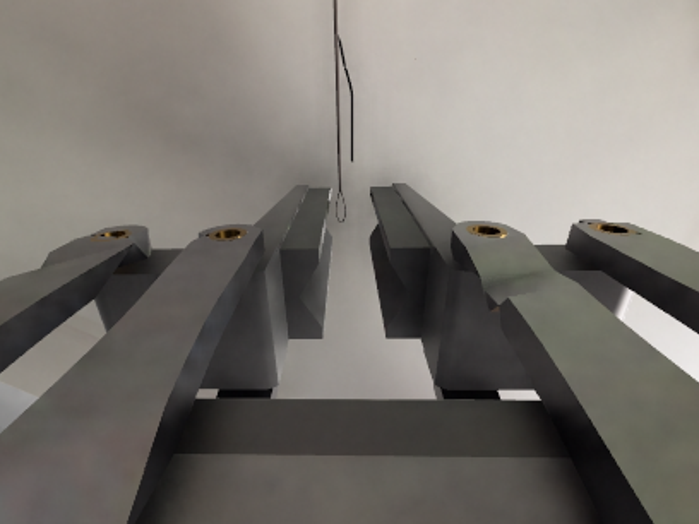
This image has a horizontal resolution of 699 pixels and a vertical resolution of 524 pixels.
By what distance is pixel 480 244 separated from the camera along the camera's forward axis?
0.048 m

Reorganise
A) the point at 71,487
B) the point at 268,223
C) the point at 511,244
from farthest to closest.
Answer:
the point at 268,223 > the point at 511,244 > the point at 71,487

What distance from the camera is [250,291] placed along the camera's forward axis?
51 millimetres

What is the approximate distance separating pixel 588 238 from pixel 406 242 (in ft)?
0.093

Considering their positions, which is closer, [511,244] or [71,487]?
[71,487]

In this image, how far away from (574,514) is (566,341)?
0.040 feet

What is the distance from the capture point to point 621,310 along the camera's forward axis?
5.4 cm

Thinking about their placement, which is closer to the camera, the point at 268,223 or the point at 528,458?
the point at 528,458

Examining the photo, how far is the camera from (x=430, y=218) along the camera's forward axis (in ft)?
0.250

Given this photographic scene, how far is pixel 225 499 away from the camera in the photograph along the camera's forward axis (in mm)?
21

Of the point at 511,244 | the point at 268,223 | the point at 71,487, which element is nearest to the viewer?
the point at 71,487

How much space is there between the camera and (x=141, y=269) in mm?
51

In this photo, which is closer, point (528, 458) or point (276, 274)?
point (528, 458)

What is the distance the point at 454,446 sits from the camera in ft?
0.081

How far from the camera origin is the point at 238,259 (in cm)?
4.3

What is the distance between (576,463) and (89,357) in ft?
0.120

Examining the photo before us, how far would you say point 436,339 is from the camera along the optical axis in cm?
6.0

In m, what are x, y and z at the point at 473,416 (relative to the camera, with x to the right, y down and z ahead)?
(0.010, 0.012, 0.027)

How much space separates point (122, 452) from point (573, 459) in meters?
0.029

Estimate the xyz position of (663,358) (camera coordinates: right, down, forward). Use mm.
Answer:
(24, 7, 26)

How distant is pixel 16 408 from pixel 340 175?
1.496 metres

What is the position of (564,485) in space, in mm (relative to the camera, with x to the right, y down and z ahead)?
(14, 14, 22)
